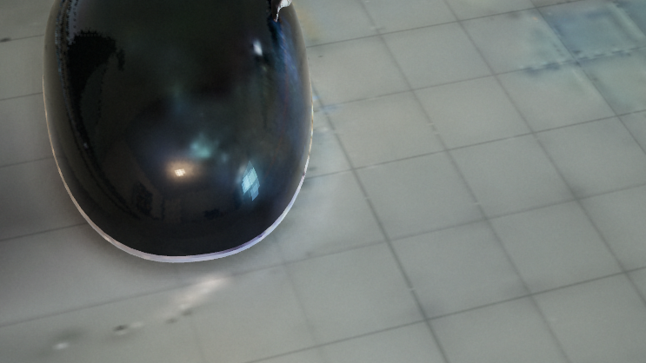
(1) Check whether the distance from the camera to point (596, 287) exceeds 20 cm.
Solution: Yes
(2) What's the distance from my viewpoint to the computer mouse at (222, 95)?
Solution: Approximately 26.3 cm
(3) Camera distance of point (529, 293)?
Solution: Approximately 26.9 cm
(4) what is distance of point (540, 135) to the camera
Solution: Approximately 30.8 cm
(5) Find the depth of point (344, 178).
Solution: Approximately 29.3 cm
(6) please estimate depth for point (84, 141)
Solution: Approximately 26.5 cm
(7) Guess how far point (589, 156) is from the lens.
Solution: Approximately 30.2 cm
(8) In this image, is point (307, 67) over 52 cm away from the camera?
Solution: No
